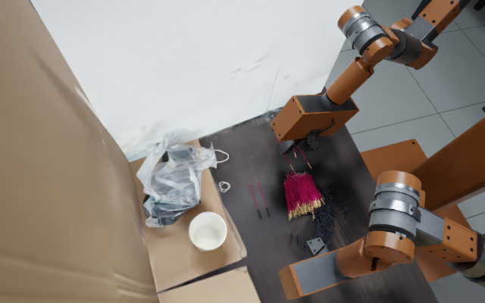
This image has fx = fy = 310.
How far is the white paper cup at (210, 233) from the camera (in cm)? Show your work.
Real size: about 7.7 cm
Edges: (194, 217), (221, 244)
Size in pixels = sqrt((221 - 194)^2 + (244 - 217)^2) = 38 px
Distance from the camera = focal length * real size / size in pixels = 310 * 7.7 / 38 = 62.8 cm
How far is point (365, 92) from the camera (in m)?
1.893
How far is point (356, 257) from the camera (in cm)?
36.2
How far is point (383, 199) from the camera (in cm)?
33.7
